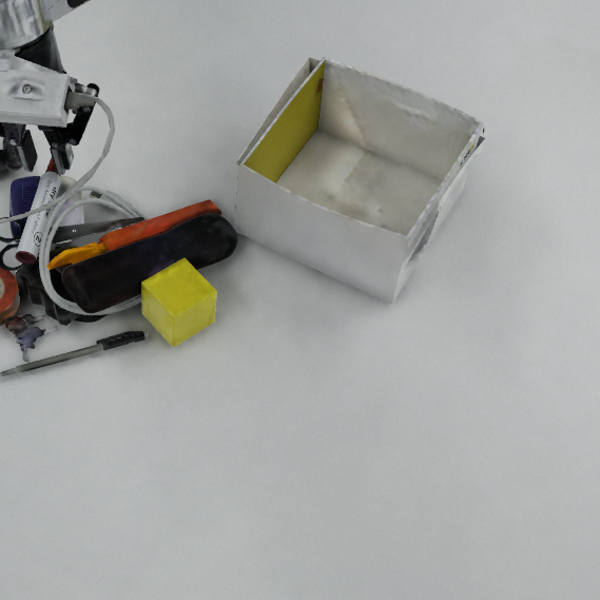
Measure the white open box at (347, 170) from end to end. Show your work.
True size: about 20.5 cm
Edges: (258, 128), (445, 217)
Size in pixels = sqrt((445 - 258)^2 + (217 - 128)^2) = 207 px
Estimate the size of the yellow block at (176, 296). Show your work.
True size: about 6.7 cm
Edges: (160, 271), (198, 332)
Size in pixels = sqrt((198 - 160)^2 + (332 - 271)^2) = 72 px
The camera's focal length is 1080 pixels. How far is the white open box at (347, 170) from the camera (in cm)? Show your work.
Depth = focal length * true size / size in pixels = 1080 * 20.5 / 207 = 107.0 cm
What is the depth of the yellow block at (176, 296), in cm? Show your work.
Depth = focal length * true size / size in pixels = 1080 * 6.7 / 72 = 100.5 cm
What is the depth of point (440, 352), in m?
1.016
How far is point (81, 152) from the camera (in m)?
1.139
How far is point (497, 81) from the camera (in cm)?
125.0
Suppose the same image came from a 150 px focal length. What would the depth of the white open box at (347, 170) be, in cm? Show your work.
Depth = focal length * true size / size in pixels = 150 * 20.5 / 207 = 14.9 cm
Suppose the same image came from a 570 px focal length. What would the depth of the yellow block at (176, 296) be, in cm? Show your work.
Depth = focal length * true size / size in pixels = 570 * 6.7 / 72 = 53.0 cm
